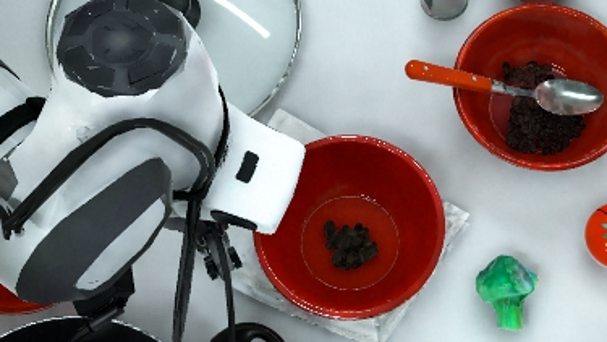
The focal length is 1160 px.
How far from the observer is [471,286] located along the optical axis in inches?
39.88

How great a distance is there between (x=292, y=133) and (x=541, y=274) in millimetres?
256

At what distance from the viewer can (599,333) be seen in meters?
0.99

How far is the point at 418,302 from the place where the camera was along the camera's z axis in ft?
3.32

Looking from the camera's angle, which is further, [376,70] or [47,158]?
[376,70]

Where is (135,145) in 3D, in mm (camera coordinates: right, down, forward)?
(-92, -14, 634)

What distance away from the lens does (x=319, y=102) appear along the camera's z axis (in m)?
1.08

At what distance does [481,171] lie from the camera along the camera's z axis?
1050 mm

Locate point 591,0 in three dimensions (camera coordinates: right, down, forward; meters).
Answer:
(0.276, -0.163, 1.103)

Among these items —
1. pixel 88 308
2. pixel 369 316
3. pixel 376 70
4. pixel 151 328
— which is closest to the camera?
pixel 88 308

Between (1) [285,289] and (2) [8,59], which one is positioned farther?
(2) [8,59]

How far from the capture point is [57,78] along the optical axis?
2.031ft

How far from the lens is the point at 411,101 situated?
3.536 feet

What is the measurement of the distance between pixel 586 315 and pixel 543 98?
19.9 cm

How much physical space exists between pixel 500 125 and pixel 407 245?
5.82 inches

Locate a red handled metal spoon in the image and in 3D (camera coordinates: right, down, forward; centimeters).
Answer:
(560, 102), at (23.5, -6.2, 105.0)

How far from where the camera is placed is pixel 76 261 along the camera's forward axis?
63.0cm

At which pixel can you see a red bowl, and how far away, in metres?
(397, 180), 1.013 metres

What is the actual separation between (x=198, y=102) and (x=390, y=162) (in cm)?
37.7
